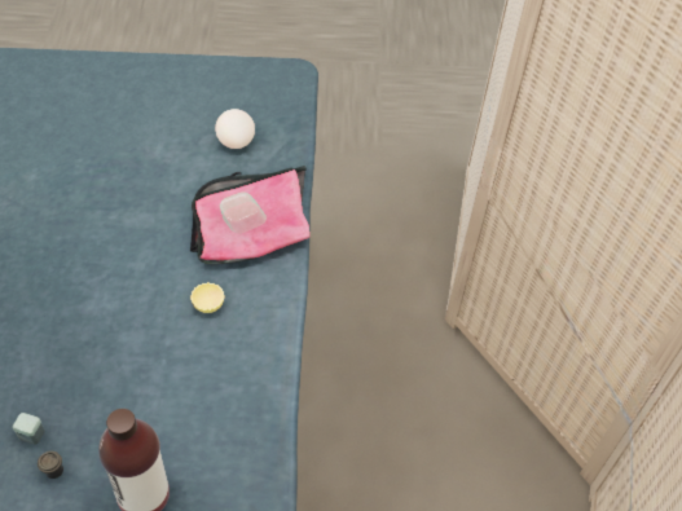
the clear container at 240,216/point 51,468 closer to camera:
Point 51,468
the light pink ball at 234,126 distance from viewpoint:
1.44m
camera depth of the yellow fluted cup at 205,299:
1.31m
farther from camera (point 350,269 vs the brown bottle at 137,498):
Point 350,269
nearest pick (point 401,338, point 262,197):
Point 262,197
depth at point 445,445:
1.99m
